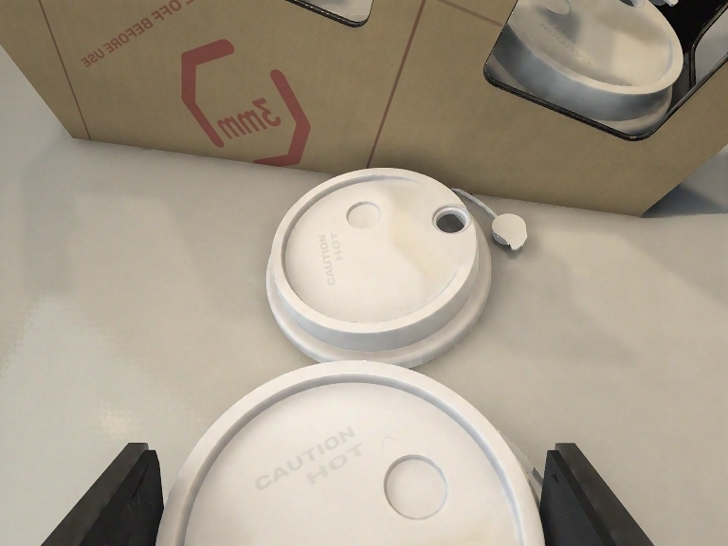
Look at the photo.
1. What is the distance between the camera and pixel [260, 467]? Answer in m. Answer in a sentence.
Along the camera's viewing axis, pixel [260, 467] is 0.114 m out.
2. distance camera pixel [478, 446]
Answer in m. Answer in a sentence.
The distance from the camera to pixel [478, 446] is 0.116 m.
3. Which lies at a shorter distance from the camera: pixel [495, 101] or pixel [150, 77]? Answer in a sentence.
Comparing pixel [495, 101] and pixel [150, 77], the smaller distance from the camera belongs to pixel [495, 101].
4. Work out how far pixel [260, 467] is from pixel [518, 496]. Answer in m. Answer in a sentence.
The distance of pixel [260, 467] from pixel [518, 496] is about 0.056 m.
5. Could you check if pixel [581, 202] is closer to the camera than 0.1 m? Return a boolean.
False
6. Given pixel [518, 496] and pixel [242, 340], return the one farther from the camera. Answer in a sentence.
Ranking pixel [518, 496] and pixel [242, 340] by depth, the farther comes out as pixel [242, 340].
